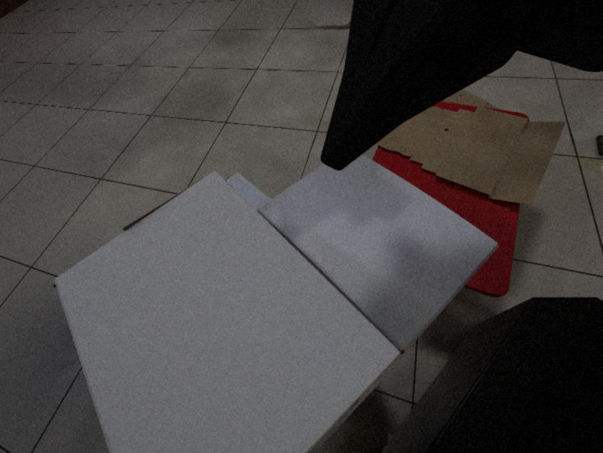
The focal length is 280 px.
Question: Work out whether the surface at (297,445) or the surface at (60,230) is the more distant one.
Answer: That would be the surface at (60,230).

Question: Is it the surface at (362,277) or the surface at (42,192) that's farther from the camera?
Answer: The surface at (42,192) is further away.

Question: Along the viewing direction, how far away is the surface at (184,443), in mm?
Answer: About 100 millimeters from the camera.

